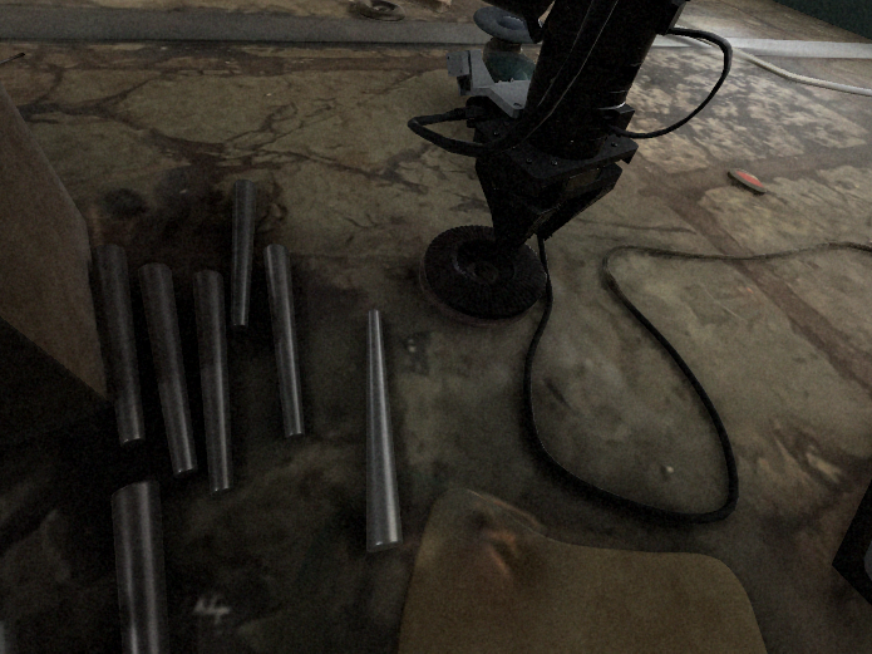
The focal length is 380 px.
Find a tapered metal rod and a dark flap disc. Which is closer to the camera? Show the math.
Tapered metal rod: pixel (378, 413), depth ≈ 23.4 cm
Dark flap disc: pixel (446, 264), depth ≈ 31.3 cm
Compare the depths: 23.4 < 31.3
Closer: tapered metal rod
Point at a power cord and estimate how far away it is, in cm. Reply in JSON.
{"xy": [710, 517], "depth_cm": 23.9}
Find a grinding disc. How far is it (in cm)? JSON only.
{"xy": [477, 321], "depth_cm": 30.1}
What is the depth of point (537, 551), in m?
0.214
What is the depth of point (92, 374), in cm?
20.8
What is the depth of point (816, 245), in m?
0.460
